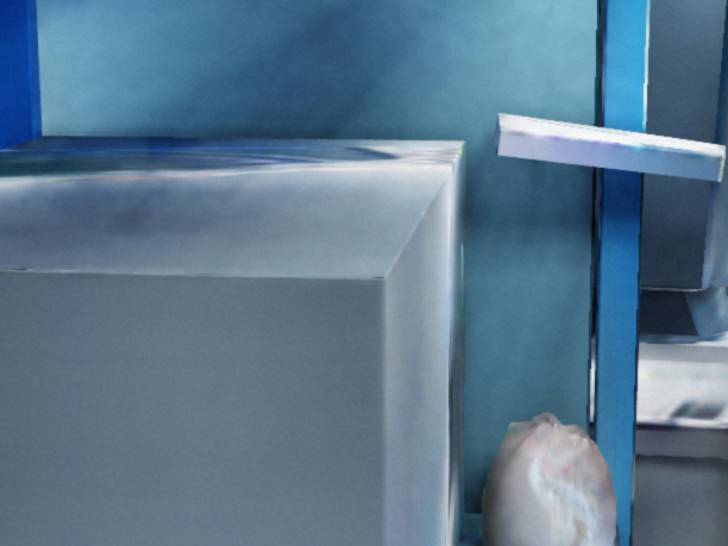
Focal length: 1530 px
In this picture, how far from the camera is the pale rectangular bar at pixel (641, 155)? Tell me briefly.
Estimated at 82.0cm.
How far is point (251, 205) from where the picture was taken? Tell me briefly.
66.9cm, roughly.
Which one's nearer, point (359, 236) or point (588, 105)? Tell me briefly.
Point (359, 236), it seems.
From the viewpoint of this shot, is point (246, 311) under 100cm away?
yes
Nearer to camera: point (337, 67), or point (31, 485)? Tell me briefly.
That would be point (31, 485).
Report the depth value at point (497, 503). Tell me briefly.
Maybe 85.5cm.
